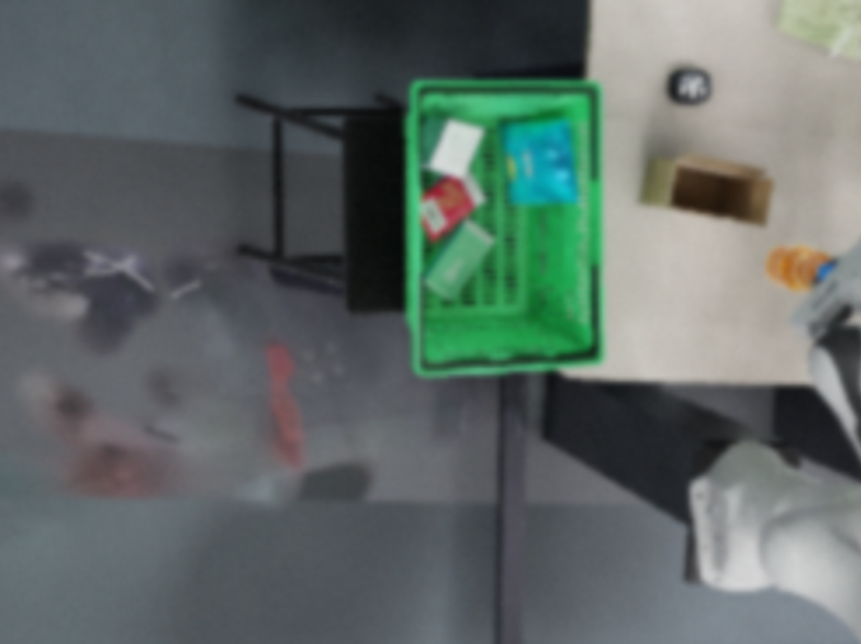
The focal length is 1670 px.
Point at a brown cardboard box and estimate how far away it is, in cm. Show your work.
Location: (680, 194)
Edges: (644, 174), (769, 199)
Size in pixels = sqrt((769 - 644)^2 + (199 - 174)^2) = 127 px
True size ≈ 19.4 cm
Distance from the camera = focal length * true size / size in pixels = 1670 * 19.4 / 127 = 255.1 cm
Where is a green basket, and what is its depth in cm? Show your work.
Location: (565, 264)
Edges: (505, 81), (505, 370)
Size in pixels = 370 - 81 = 289 px
True size ≈ 40.1 cm
Distance from the camera = focal length * true size / size in pixels = 1670 * 40.1 / 289 = 231.7 cm
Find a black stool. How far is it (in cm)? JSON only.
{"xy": [379, 236], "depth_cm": 247.0}
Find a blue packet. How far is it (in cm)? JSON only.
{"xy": [537, 169], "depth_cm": 243.6}
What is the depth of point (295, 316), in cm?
311.6
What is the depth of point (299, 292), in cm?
311.8
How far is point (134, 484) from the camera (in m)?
3.019
